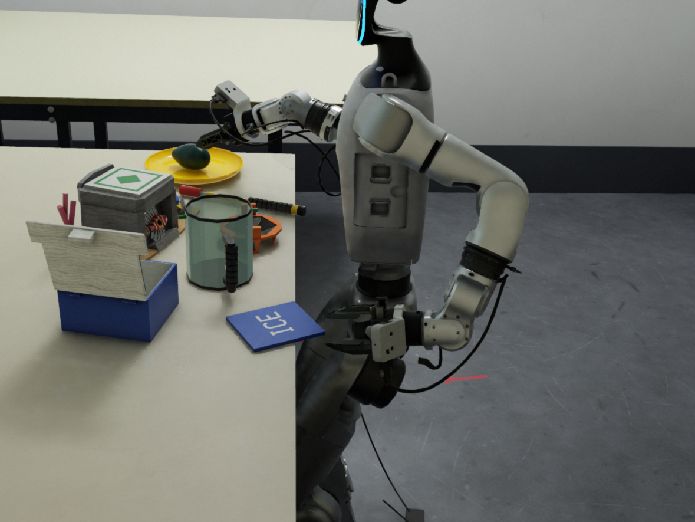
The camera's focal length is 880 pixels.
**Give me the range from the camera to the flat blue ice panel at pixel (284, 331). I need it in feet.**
4.1 ft

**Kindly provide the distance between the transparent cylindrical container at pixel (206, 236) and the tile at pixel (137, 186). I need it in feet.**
0.7 ft

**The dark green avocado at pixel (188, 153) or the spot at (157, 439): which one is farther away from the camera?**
the dark green avocado at pixel (188, 153)

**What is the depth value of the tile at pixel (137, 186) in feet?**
4.8 ft

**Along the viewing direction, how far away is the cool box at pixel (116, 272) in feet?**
3.8 ft

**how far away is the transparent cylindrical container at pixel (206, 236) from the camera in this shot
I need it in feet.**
4.4 ft

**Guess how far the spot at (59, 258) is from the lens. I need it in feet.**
3.8 ft

